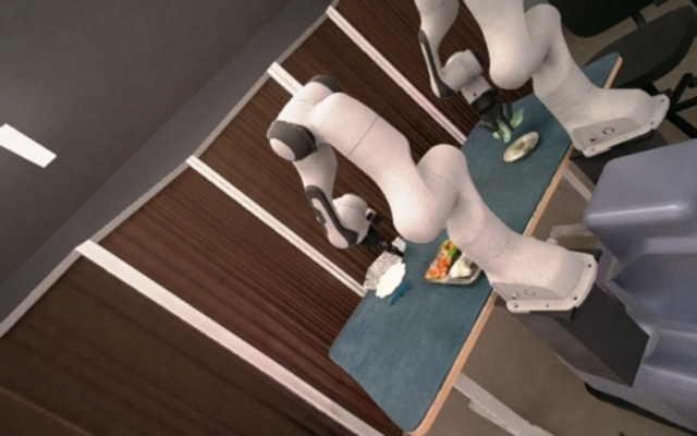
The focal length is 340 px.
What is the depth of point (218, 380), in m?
1.38
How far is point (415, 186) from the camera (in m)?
0.68
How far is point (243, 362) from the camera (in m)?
1.42
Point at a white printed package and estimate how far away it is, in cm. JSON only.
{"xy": [460, 270], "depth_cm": 101.6}
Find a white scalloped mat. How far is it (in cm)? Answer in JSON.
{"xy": [386, 281], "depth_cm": 144.7}
